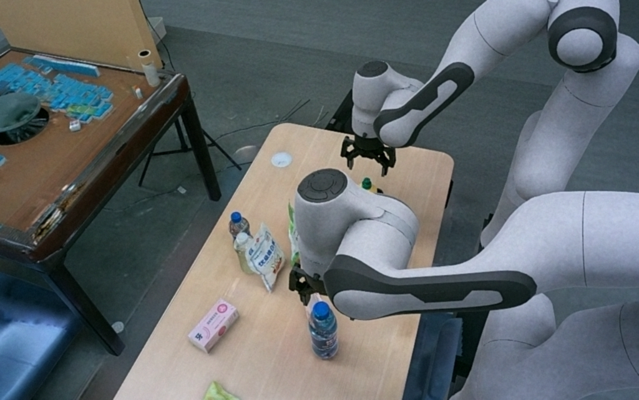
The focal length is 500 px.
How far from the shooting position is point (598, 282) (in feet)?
1.78

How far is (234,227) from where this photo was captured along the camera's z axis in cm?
145.1

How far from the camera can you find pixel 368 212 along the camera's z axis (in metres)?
0.67

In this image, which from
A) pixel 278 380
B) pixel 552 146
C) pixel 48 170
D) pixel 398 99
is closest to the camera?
pixel 552 146

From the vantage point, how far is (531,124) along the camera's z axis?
1.13m

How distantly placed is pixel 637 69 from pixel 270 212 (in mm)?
1088

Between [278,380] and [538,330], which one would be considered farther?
[278,380]

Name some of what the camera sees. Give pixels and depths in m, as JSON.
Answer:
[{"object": "large blue bottle", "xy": [324, 341], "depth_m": 1.229}]

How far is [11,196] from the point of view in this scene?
1.70 meters

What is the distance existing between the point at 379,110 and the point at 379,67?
0.337 ft

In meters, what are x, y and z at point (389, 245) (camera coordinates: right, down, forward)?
(0.090, 0.059, 0.647)

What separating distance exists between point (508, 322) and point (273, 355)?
70.3 centimetres

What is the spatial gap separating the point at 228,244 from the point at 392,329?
1.868 feet

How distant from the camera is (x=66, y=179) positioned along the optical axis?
5.733 ft

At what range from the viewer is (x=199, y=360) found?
1323mm

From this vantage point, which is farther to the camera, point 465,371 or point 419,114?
point 465,371

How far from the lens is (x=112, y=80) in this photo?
2.12 metres

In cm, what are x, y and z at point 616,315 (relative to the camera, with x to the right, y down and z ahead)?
(39.8, 15.4, 66.7)
